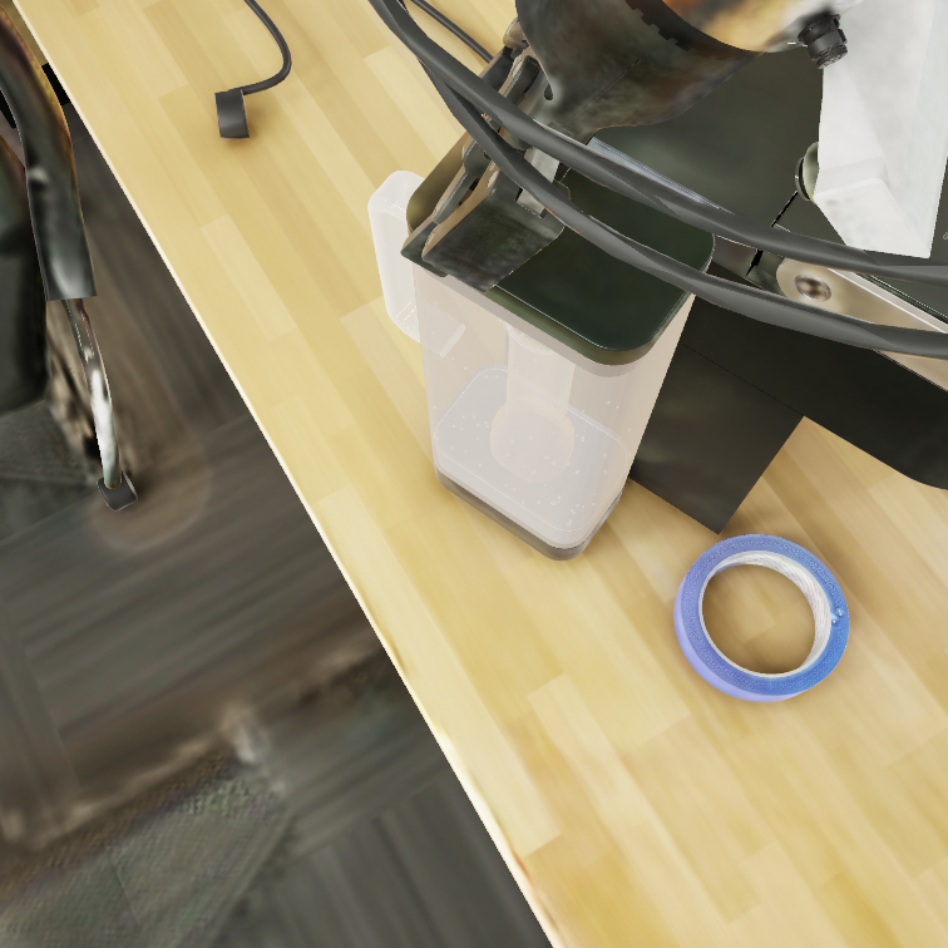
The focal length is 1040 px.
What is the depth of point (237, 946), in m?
1.302
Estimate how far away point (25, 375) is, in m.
1.081
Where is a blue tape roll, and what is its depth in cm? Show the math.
Location: (808, 676)
Opposite edges: (699, 557), (822, 680)
Span in the image = √((822 - 699)² + (680 - 557)²) = 174 px
Physical span ≈ 10.3 cm
Depth = focal length × physical span / span in the image = 1040 × 10.3 / 174 = 61.6 cm
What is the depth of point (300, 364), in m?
0.765
